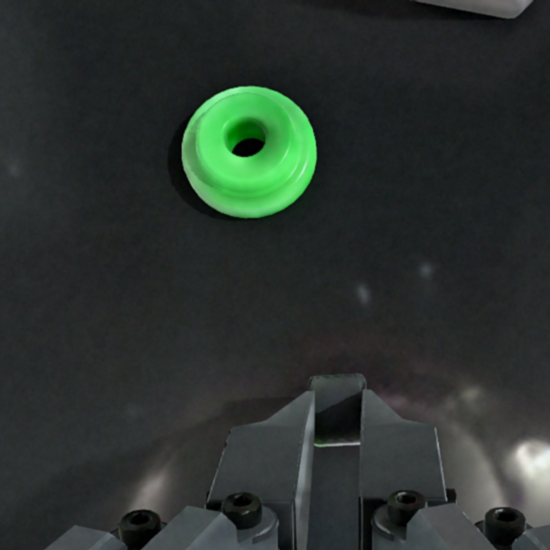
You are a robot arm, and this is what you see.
The green ring measures 0.033 m across.
Seen from the camera, the green ring lies at a depth of 0.219 m.
